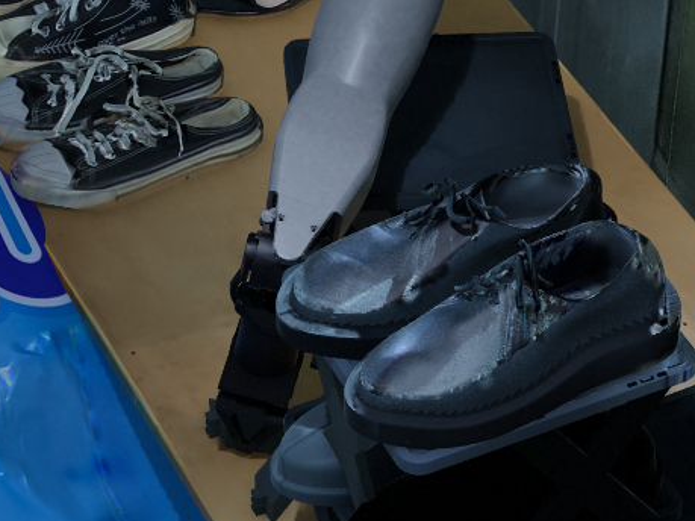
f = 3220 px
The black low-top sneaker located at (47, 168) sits 3.20 m from the camera.
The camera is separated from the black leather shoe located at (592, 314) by 2.52 m.
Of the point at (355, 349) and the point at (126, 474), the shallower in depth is the point at (355, 349).
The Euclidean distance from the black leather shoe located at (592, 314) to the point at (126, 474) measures 0.70 m.
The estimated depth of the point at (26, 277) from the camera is 3.14 m.
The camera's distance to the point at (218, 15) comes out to 3.45 m.
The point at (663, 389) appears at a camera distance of 2.57 m.
